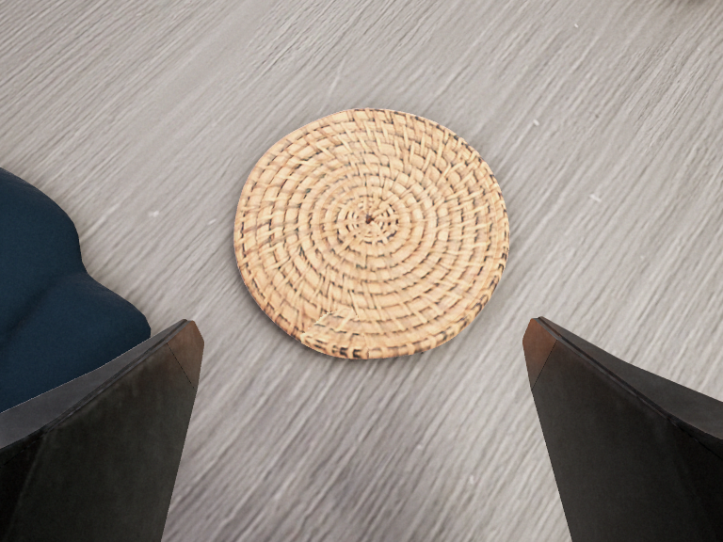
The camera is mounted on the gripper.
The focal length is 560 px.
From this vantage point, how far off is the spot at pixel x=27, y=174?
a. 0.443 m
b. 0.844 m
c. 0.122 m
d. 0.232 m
d. 0.232 m
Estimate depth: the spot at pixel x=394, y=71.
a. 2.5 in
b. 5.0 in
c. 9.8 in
c. 9.8 in
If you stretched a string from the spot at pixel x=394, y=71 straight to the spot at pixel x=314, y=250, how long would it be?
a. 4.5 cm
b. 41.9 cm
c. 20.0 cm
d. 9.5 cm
d. 9.5 cm
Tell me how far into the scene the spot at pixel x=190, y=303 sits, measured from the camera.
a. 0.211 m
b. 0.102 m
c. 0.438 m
a. 0.211 m
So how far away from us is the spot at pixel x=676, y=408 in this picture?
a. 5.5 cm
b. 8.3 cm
b. 8.3 cm
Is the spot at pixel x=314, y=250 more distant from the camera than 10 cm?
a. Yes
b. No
a. Yes
